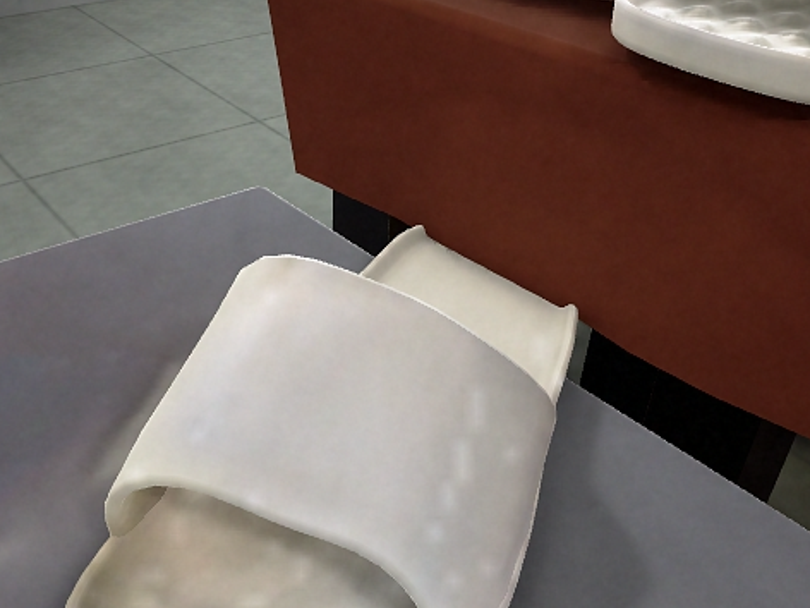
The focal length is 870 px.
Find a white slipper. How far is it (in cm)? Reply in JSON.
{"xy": [429, 416], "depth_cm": 22.3}
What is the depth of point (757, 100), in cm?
25.4
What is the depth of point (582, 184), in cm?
30.2
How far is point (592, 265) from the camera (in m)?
0.31
